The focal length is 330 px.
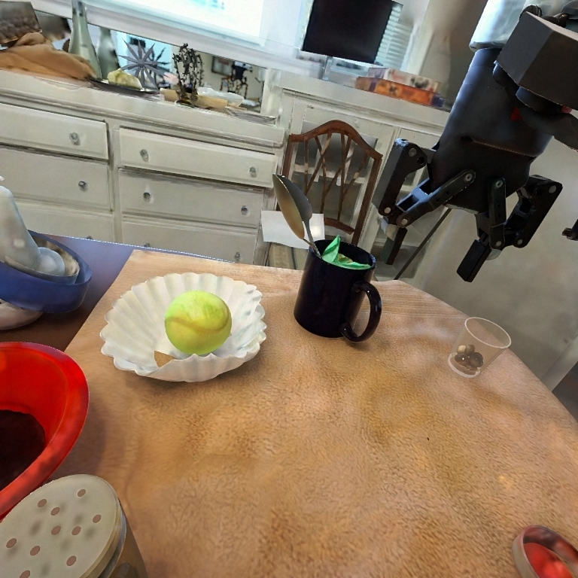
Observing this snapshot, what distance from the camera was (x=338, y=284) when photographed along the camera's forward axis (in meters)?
0.370

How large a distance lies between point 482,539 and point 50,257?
45.0cm

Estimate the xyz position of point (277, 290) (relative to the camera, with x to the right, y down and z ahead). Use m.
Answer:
(-0.017, 0.003, 0.474)

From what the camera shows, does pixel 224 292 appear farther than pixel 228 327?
Yes

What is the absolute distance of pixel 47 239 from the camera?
377 millimetres

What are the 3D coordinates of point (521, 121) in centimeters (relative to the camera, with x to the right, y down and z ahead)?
(15.7, -11.3, 22.6)

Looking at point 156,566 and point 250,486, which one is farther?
point 250,486

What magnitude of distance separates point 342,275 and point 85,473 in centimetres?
27.6

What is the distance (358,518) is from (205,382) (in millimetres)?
164

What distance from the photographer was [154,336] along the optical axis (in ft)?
1.130

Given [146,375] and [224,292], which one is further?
[224,292]

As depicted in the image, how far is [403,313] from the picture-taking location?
492 mm

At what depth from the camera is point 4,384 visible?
241 mm

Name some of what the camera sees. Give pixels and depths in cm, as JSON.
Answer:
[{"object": "clear cup", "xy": [479, 333], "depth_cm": 39.8}, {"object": "metal spoon", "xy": [286, 201], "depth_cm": 33.8}, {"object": "black mug", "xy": [317, 297], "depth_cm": 38.5}, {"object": "chair", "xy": [292, 138], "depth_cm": 141.2}, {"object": "tennis ball", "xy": [195, 318], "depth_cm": 30.0}]

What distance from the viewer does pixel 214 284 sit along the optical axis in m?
0.386

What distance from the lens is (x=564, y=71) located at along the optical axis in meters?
0.159

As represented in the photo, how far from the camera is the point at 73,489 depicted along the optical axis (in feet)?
0.424

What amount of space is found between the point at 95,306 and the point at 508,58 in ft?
1.339
